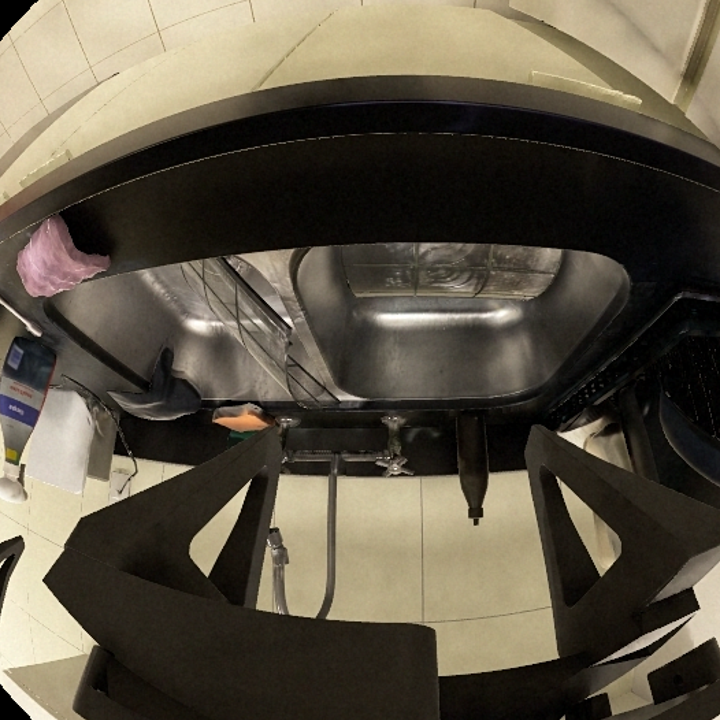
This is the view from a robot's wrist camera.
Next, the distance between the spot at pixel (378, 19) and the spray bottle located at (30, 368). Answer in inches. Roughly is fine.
Somewhere around 31in.
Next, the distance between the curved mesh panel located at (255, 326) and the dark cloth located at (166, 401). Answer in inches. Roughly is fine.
Somewhere around 15in.
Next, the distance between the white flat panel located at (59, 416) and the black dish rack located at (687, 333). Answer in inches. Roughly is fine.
Somewhere around 42in.
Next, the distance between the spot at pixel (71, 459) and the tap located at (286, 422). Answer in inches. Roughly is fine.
Somewhere around 19in.
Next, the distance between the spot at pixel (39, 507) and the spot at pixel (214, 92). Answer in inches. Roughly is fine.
Somewhere around 47in.
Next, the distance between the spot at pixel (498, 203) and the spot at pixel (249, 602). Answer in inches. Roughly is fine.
Somewhere around 10in.
